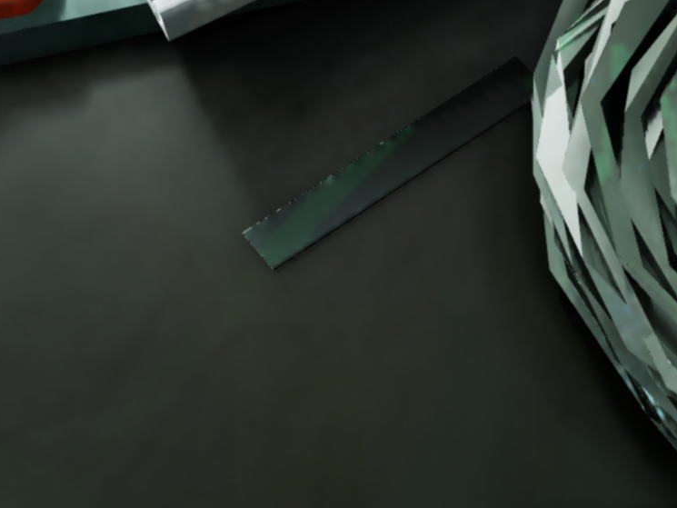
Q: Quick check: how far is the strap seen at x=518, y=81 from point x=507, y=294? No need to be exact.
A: 2 inches
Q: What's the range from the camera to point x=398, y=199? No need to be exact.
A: 10 inches
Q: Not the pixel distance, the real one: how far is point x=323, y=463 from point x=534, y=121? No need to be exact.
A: 4 inches
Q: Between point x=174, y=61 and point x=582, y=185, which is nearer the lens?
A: Point x=582, y=185
